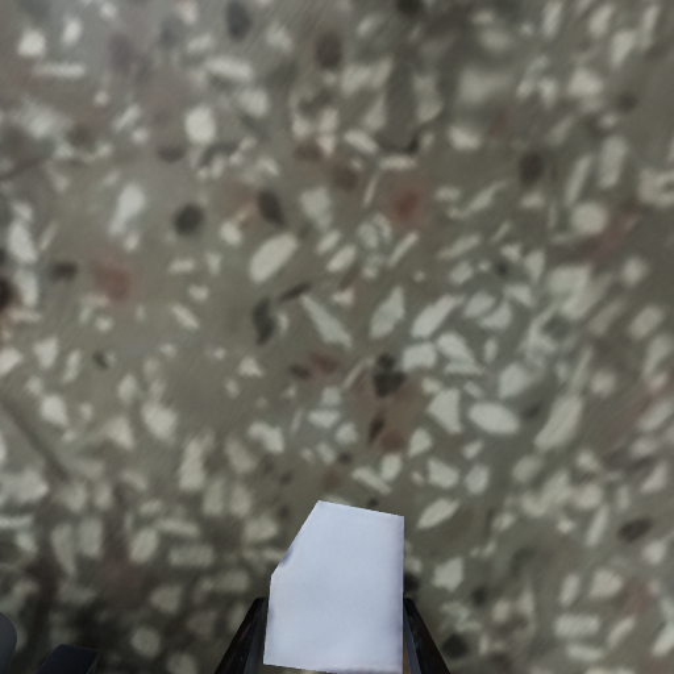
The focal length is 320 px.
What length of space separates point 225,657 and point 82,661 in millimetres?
41

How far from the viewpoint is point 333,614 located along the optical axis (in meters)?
0.08

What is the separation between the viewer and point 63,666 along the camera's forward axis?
7.5cm

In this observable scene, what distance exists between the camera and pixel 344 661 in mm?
79

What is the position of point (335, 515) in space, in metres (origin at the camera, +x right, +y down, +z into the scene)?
(0.000, 0.045, 0.080)

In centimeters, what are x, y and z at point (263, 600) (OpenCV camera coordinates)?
(-1.9, 6.7, 8.2)

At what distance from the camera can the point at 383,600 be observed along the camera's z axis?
0.263ft

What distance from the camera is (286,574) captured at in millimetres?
78

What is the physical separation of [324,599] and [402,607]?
20 mm

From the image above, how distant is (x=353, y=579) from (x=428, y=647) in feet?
0.07

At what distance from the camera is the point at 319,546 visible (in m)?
0.08

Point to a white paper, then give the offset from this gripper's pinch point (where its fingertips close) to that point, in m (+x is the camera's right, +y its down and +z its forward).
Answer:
(350,596), offset (0.004, -0.006, -0.005)

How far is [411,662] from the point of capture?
7.3cm

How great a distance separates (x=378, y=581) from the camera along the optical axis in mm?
80
